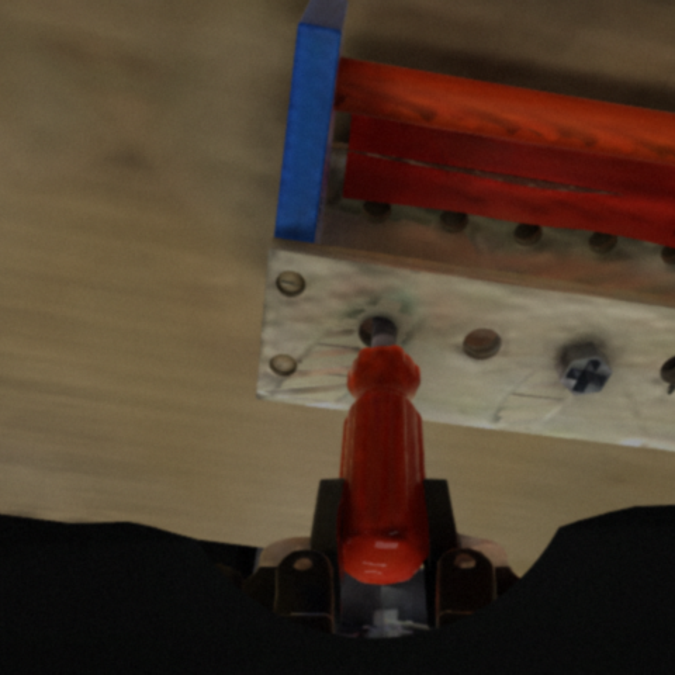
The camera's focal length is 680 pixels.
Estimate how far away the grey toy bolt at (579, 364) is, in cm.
26.4
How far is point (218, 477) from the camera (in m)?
0.476
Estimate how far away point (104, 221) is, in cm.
36.3
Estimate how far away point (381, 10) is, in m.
0.303
